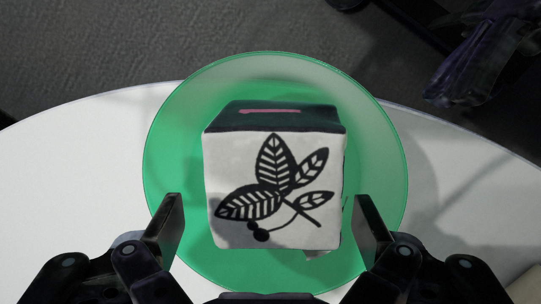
1. Along the gripper's pointing direction, how far is the fingertip plane from the surface at [486, 184]? Tell me briefly.
7.0 centimetres.
2. How big is the sideways gap from the hand to the surface at [486, 184], and which way? Tell me briefly.
Close to 17.3 centimetres to the right.
3. distance camera the surface at [491, 150]
Answer in a sentence.
The depth is 24.2 centimetres.
4. How far is the surface at [51, 173] in front of your fingers, counting only the direction they point? Tell me briefly.
Looks like 10.9 centimetres.
5. Gripper needs to go left or right to reach the surface at [51, 173]? Tell me briefly.
Confirmed: left.
6. Right or left: which way to slide the gripper toward the surface at [491, 150]? Tell me briefly.
Going by the photo, right.
